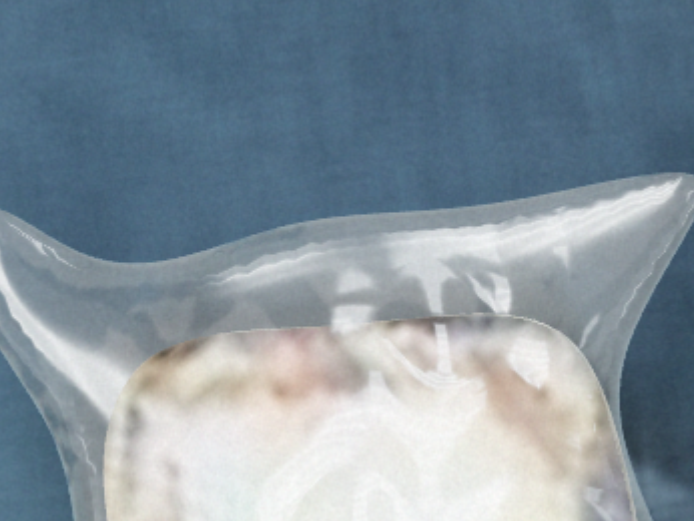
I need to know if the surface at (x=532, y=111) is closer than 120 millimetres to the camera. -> No
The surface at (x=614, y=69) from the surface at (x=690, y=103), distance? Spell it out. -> Fourteen millimetres
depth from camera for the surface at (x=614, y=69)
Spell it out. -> One hundred seventy-two millimetres
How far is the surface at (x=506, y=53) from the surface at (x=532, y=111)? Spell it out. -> Eleven millimetres
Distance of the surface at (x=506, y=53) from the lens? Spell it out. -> One hundred seventy-four millimetres
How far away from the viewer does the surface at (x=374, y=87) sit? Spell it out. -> One hundred seventy-five millimetres
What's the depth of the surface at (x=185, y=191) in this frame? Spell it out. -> One hundred seventy-six millimetres
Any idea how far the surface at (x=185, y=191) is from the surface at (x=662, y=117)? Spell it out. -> Eighty-one millimetres
